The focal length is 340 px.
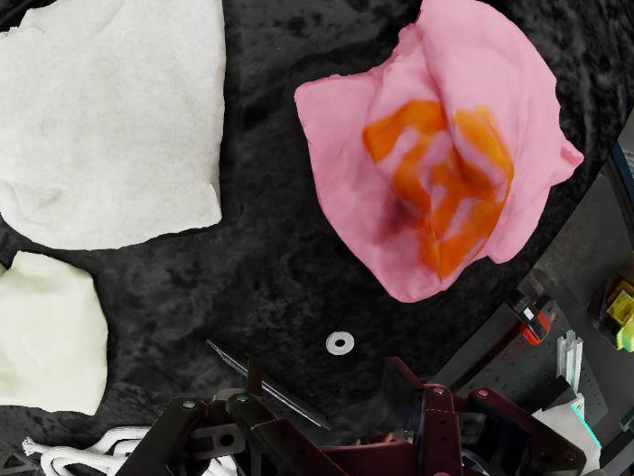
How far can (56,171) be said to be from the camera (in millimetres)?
128

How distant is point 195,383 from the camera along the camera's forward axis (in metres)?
0.245

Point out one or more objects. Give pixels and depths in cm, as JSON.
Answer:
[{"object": "pale green cloth", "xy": [23, 342], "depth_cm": 16.7}, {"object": "pen", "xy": [321, 420], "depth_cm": 26.2}, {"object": "emergency stop button", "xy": [632, 302], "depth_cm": 27.0}, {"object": "white rope", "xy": [120, 459], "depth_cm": 24.4}, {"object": "white cloth", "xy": [72, 173], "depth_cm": 13.4}, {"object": "pink cloth", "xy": [467, 189], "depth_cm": 13.7}]

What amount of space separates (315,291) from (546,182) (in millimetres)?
167

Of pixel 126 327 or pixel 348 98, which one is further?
pixel 126 327

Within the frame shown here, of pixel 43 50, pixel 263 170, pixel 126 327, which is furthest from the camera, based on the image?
pixel 126 327

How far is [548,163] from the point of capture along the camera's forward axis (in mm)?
165

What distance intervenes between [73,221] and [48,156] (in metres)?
0.042

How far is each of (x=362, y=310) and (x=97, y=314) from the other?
0.196m

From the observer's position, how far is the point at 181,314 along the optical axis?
22.3cm

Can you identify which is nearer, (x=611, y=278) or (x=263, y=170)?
(x=263, y=170)

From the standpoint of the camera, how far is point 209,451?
0.313 feet

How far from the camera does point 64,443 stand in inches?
10.28

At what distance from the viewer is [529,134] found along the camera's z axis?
16.2 cm

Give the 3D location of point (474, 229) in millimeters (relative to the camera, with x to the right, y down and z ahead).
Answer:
(69, -5, 137)

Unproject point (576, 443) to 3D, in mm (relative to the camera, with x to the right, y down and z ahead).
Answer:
(316, 222, 260)

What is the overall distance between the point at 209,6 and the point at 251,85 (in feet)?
0.177

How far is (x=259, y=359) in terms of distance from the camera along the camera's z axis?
0.148 metres
